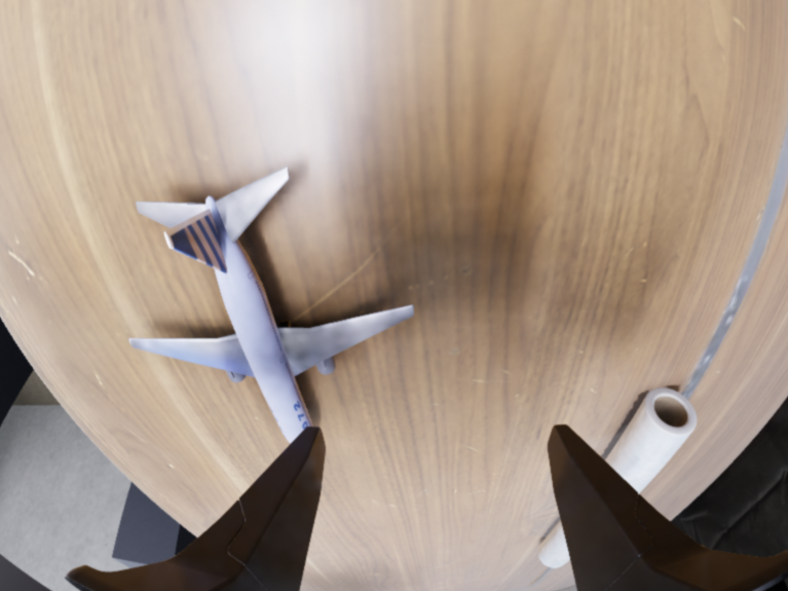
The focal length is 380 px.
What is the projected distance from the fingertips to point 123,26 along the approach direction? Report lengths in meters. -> 0.037 meters ahead.
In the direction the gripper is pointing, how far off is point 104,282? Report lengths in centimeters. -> Something like 4.6 centimeters.
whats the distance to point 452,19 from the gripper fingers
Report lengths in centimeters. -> roughly 13.3 centimeters
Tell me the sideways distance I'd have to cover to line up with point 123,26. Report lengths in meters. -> Estimate: 0.106 meters to the left.
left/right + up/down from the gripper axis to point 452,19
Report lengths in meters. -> The gripper should go 0.005 meters to the right and 0.122 meters up.
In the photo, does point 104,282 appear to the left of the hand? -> Yep.
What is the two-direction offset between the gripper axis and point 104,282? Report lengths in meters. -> To line the gripper up with point 104,282 in its own frame, it should move 0.150 meters to the left and 0.036 meters up.
